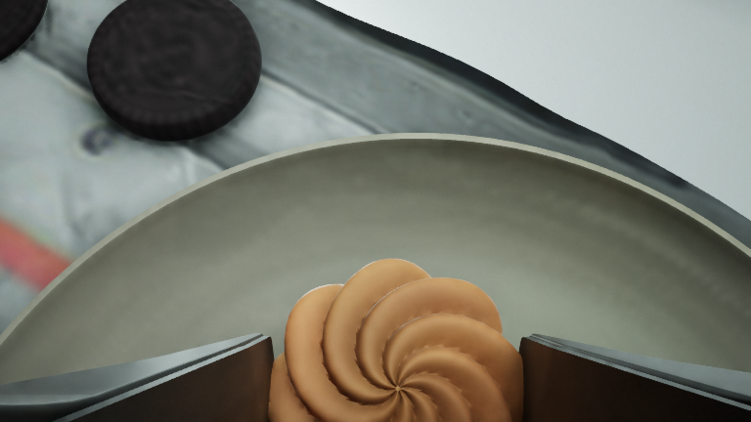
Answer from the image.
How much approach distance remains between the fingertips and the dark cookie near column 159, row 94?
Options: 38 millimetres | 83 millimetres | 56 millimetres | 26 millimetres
83 millimetres
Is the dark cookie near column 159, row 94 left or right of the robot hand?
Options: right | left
left
